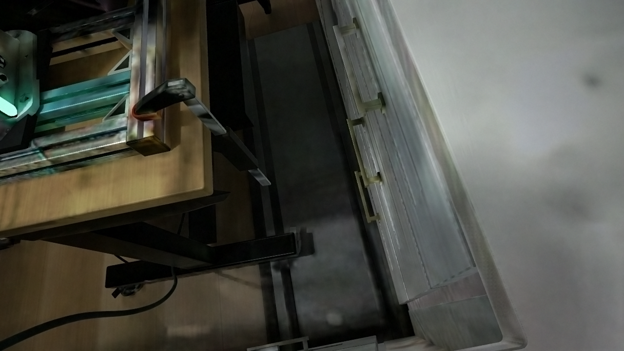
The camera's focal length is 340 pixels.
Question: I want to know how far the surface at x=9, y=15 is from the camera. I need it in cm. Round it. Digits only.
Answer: 50

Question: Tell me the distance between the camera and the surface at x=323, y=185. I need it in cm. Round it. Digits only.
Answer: 117

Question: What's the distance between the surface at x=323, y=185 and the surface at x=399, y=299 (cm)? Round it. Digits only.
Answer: 46

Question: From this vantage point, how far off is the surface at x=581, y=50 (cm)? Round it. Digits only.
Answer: 20

